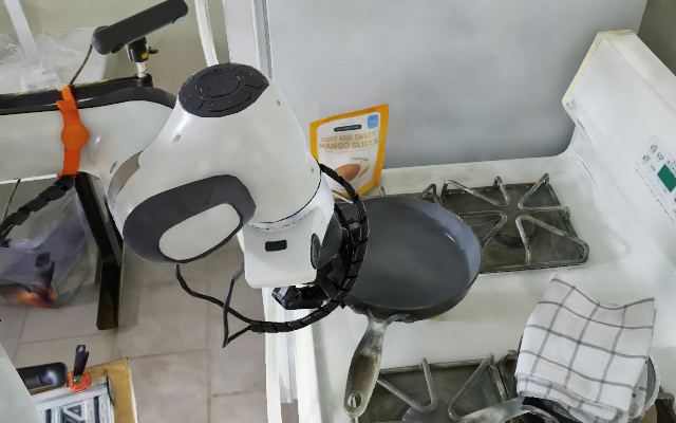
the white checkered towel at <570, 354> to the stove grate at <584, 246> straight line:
15.0 in
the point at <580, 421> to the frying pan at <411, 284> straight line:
9.8 in
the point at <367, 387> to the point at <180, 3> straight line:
27.8 in
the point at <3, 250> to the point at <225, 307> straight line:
66.3 in
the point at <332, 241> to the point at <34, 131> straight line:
11.4 in
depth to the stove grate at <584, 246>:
44.7 in
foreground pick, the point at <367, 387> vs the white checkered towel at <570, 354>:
the point at <367, 387>
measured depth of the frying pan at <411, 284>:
33.1 in
